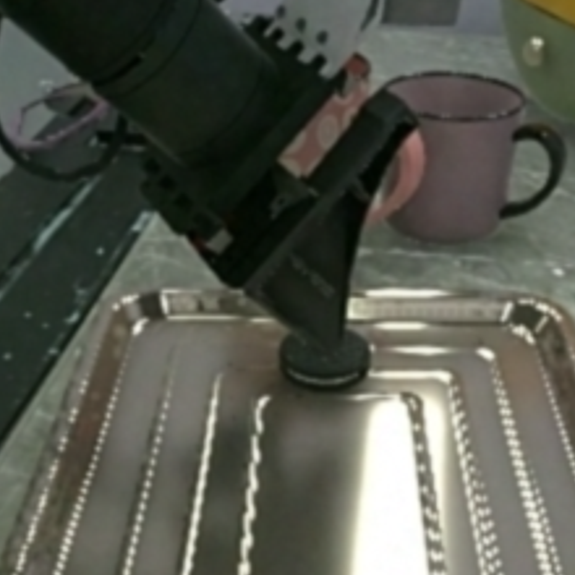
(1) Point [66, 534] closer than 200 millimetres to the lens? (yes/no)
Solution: No.
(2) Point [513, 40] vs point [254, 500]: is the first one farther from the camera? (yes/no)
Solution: Yes.
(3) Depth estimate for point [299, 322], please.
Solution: Close to 437 millimetres.
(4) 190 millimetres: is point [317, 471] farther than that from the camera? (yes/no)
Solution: Yes.
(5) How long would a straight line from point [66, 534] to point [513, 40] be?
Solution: I'd say 598 millimetres.
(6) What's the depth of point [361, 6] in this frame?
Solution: Approximately 382 millimetres.
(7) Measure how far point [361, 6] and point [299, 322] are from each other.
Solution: Estimated: 136 millimetres.
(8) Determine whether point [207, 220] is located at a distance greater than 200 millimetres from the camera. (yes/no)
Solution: Yes.
